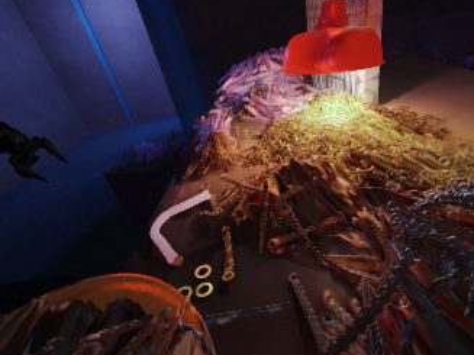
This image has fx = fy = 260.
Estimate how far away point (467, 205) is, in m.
0.243
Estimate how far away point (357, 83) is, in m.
0.905
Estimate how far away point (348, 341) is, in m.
0.227
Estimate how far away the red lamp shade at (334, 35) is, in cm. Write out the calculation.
Actual size ≈ 21.0 cm
Endpoints: (290, 40), (376, 32)
Size in the image = √((376 - 290)² + (40 - 32)²) = 86 px
Distance from the camera = focal length × actual size / size in the image = 260 × 21.0 / 86 = 63.5 cm
